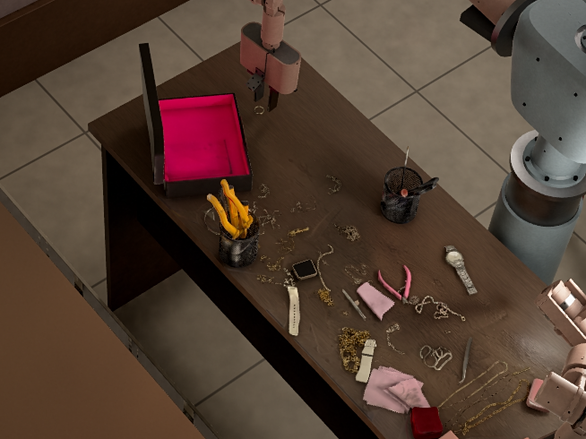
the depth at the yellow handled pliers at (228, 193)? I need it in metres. About 2.80 metres
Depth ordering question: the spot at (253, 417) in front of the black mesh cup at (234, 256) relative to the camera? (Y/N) N
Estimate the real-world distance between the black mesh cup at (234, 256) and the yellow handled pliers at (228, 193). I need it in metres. About 0.16 metres
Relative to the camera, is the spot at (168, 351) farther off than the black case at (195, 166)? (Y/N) Y
